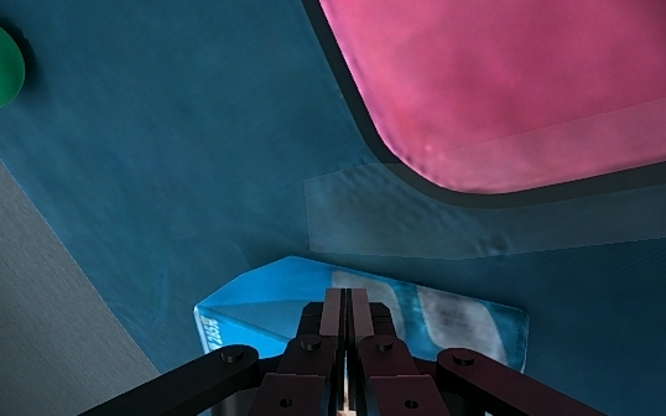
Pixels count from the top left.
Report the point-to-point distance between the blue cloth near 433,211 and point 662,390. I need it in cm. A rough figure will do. About 12 centimetres.
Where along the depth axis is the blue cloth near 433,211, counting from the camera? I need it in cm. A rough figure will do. Close to 18 centimetres.
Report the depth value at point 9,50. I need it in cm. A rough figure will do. I'd estimate 23 centimetres.
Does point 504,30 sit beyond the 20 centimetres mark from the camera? No.
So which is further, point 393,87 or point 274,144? It's point 274,144.
